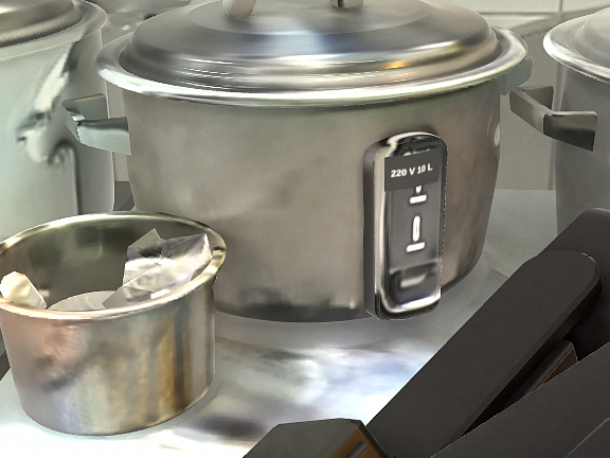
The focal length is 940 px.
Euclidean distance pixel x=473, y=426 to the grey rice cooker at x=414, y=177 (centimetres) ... 46
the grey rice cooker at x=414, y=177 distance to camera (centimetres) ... 83
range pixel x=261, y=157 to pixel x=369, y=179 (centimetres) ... 10
